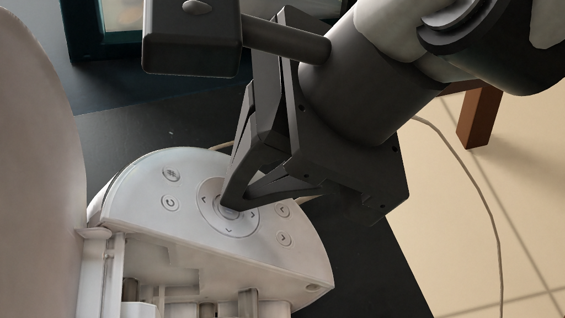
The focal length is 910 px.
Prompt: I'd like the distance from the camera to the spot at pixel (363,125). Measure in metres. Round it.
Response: Roughly 0.42m.

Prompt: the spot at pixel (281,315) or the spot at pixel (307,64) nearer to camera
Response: The spot at pixel (307,64).

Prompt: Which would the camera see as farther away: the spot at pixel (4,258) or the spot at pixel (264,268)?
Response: The spot at pixel (264,268).

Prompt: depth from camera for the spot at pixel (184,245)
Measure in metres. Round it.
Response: Roughly 0.48m.

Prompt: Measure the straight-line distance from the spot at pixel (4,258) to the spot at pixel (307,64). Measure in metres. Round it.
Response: Roughly 0.16m.

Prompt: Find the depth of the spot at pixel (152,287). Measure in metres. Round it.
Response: Roughly 0.52m.

